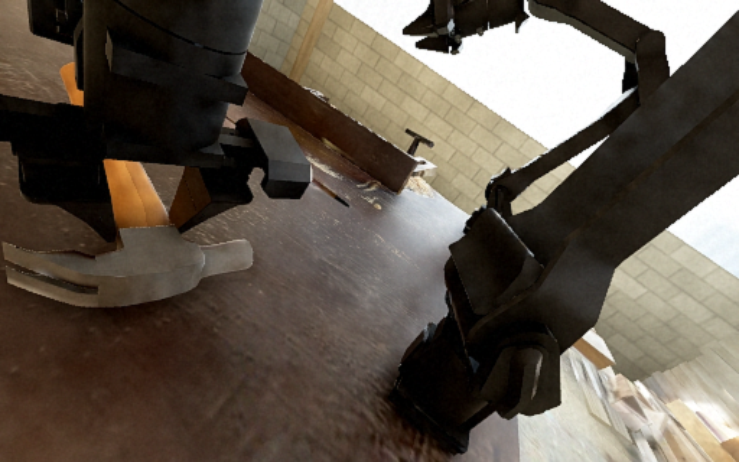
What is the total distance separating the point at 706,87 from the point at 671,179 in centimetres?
4.0

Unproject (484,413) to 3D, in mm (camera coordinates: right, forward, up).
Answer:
(82, 203, -131)

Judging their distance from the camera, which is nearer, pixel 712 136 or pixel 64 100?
pixel 712 136

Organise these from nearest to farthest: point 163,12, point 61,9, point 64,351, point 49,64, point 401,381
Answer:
point 163,12
point 61,9
point 64,351
point 401,381
point 49,64

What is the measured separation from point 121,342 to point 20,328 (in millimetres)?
46

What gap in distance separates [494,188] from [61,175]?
602 mm

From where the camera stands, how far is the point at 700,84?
0.12 m

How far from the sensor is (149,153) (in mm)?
134

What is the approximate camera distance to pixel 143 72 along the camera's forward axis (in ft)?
0.35

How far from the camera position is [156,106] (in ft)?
0.40

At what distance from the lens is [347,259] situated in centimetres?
34.8

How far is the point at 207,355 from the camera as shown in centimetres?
18.6

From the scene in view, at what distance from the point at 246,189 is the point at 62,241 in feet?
0.45

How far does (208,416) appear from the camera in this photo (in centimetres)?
16.1

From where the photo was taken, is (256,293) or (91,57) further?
(256,293)

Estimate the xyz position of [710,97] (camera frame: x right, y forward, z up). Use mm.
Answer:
(140, 116, 55)

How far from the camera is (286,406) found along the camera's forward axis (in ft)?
0.60

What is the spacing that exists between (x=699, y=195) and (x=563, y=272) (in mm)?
65

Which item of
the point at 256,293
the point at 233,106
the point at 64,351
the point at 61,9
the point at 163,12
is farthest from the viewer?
the point at 233,106

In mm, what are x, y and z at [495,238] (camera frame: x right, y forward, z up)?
(74, 165, -5)

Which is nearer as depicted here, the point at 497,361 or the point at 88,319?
the point at 497,361

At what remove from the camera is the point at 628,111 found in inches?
18.51

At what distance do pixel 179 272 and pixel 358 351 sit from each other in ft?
0.50
